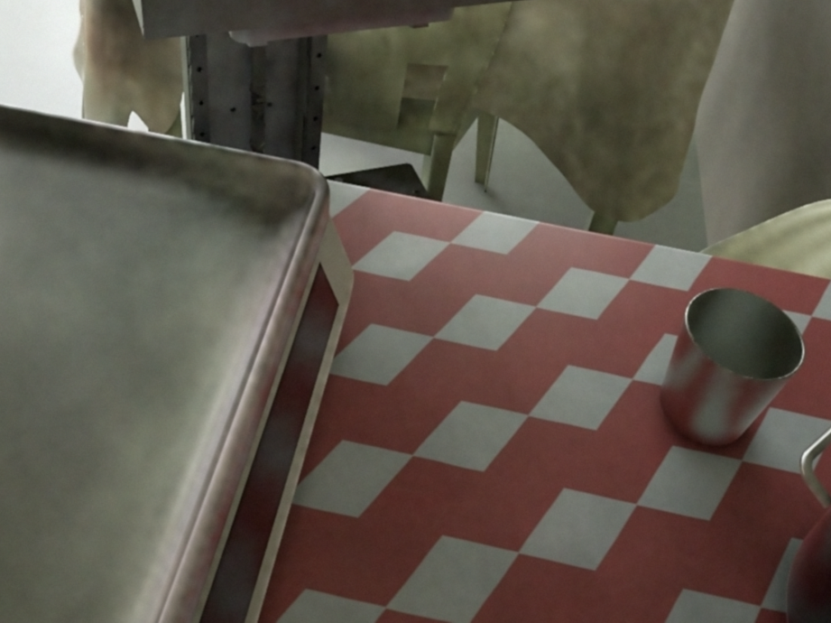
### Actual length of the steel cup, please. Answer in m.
0.094 m

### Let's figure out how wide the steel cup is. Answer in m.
0.064 m

